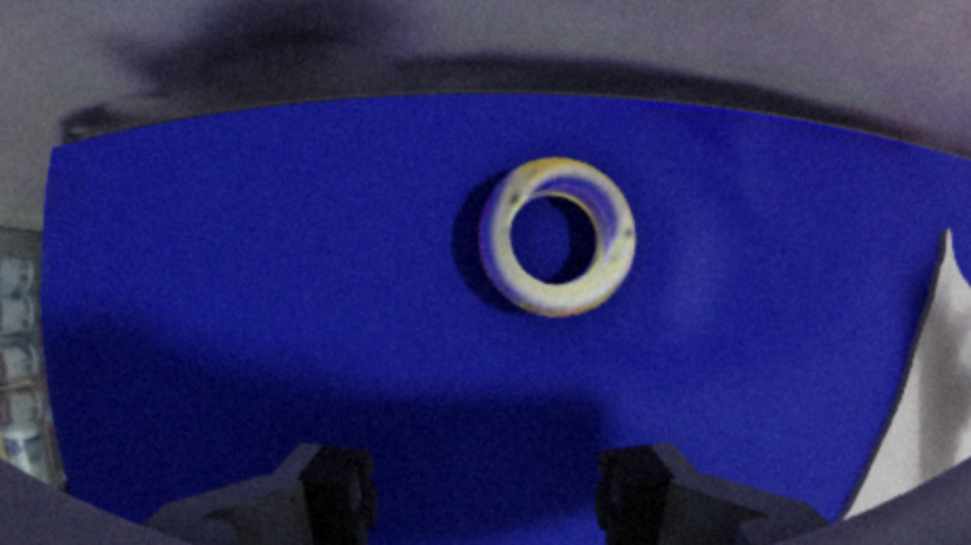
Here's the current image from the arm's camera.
Input: Work out how far the gripper fingertips are from the spot at pixel 955,362. Round it. Say it as you would aloud.
Output: twenty-two centimetres
Input: How far does the hand need to go straight ahead to be even with the spot at pixel 594,211? Round it. Say it as you would aloud.
Output: four centimetres
Input: what's the forward distance to the spot at pixel 944,445 from the fingertips along the gripper's pointing direction
Round it. Say it as you would aloud.
Output: three centimetres
Input: Is the gripper pointing at the spot at pixel 594,211 tightly enough, meaning within 4 centimetres?
Output: nope
Input: Which one, up or down in the camera frame, makes the tool point straight at the spot at pixel 944,445?
Output: down
Input: hmm, the spot at pixel 944,445... left of my hand or right?
Output: right
